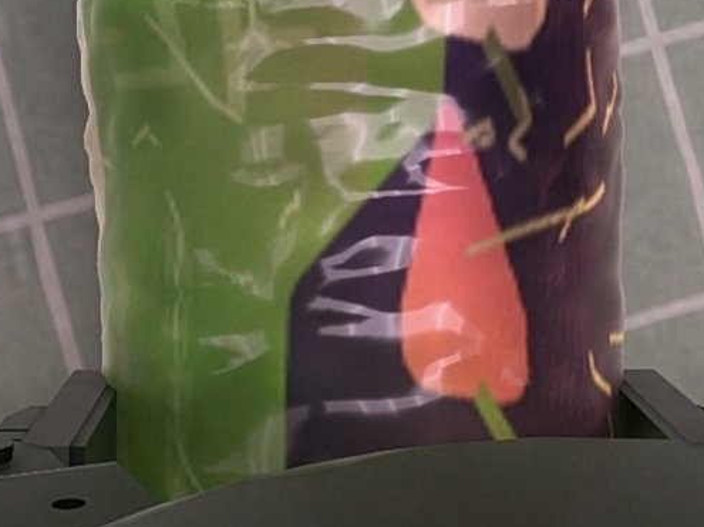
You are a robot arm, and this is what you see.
Question: Give me the range from the camera to the surface at column 150, row 247. A rough figure will do. Say it as you would aloud.
Answer: Fourteen centimetres.

Question: Report the depth value at the surface at column 498, row 14. A rough figure will do. Say it as you would aloud.
Answer: Fourteen centimetres.

Question: Looking at this photo, what's the depth of the surface at column 423, row 137? A rough figure will do. Say it as you would aloud.
Answer: Thirteen centimetres.

Question: please estimate depth for the surface at column 590, row 414
A rough figure will do. Say it as you would aloud.
Answer: Fifteen centimetres.

Question: For this image, is the surface at column 125, row 317 less than 8 centimetres away from the camera? Answer yes or no.
Answer: No.

Question: Give the depth of the surface at column 444, row 23 relative to the camera. A rough figure will do. Say it as you would aloud.
Answer: Thirteen centimetres.

Question: Tell me the distance from the viewpoint to the surface at column 123, row 392. A rough figure will do. Say it as you would aloud.
Answer: Fifteen centimetres.

Question: How far is it from the surface at column 590, row 414 over to the surface at column 444, row 23? A rough figure will do. Say it as you would aloud.
Answer: Five centimetres.

